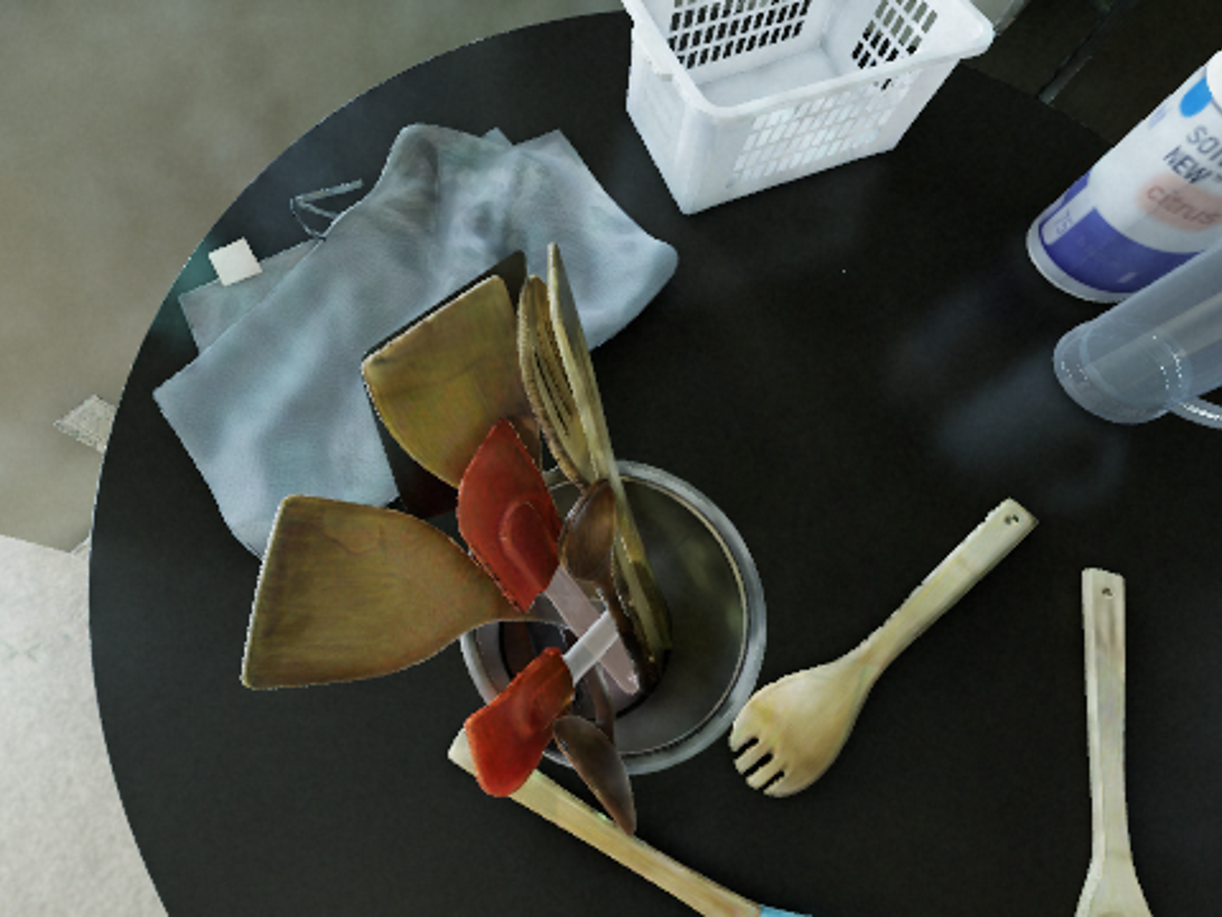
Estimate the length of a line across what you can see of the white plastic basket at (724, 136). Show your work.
True size ≈ 27.5 cm
Edges: (626, 106), (920, 106)
Size in pixels = 920 − 626 = 294 px
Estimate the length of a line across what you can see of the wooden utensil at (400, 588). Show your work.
True size ≈ 6.1 cm
Edges: (394, 509), (407, 667)
Size in pixels = √((407 − 394)² + (667 − 509)²) = 159 px
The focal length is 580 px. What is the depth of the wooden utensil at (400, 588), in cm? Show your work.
Distance = focal length × true size / size in pixels = 580 × 6.1 / 159 = 22.3 cm
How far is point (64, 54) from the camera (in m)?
0.630
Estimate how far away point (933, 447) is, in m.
0.475
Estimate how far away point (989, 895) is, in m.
0.366
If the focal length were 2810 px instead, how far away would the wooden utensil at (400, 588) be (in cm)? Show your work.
Distance = focal length × true size / size in pixels = 2810 × 6.1 / 159 = 107.8 cm
